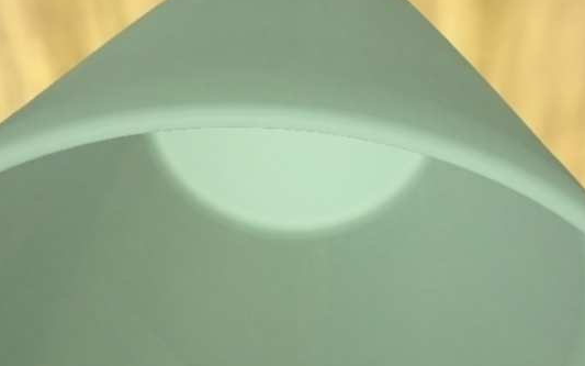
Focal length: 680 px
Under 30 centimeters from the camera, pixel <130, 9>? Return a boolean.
true

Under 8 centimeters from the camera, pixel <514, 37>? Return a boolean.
false

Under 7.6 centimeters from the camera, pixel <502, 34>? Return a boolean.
false

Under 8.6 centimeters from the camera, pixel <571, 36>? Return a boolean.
false

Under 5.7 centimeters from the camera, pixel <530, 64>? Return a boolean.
false

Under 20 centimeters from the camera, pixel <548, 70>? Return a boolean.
true

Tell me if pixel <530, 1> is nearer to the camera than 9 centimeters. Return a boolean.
false

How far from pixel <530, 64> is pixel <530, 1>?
approximately 1.3 centimeters

